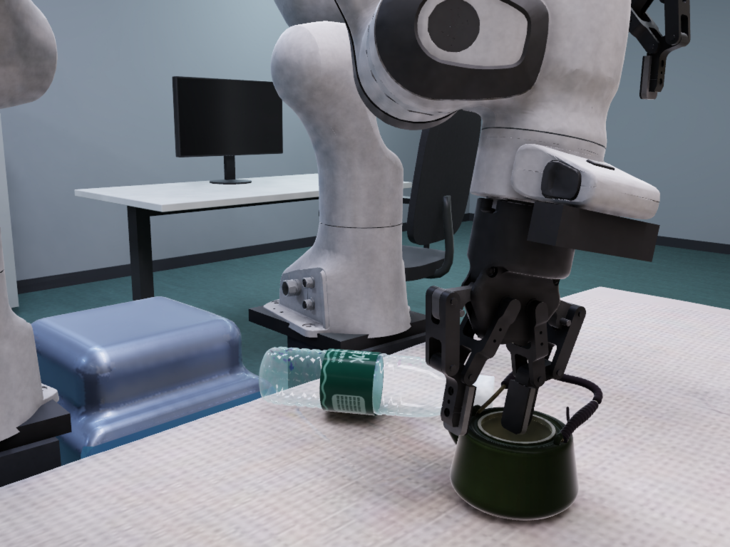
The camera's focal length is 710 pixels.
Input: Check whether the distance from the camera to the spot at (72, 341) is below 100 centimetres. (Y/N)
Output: Y
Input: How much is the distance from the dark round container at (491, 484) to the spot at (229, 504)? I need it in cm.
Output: 19.7
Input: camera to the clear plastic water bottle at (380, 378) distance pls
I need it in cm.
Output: 67.4
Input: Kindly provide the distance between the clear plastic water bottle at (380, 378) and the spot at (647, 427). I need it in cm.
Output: 26.1
